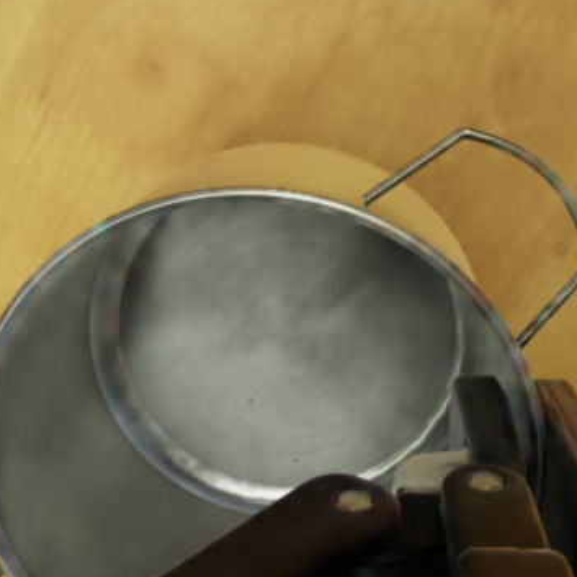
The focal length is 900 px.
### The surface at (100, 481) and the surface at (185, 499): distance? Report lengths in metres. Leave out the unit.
0.027

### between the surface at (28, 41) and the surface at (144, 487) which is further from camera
surface at (28, 41)

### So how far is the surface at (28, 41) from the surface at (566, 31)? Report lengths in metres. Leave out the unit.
0.142

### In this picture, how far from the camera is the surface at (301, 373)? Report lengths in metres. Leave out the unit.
0.212

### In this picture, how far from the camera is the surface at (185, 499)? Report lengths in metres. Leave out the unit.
0.215

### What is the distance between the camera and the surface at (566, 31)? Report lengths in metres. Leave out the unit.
0.233

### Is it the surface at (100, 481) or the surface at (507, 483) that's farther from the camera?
surface at (100, 481)

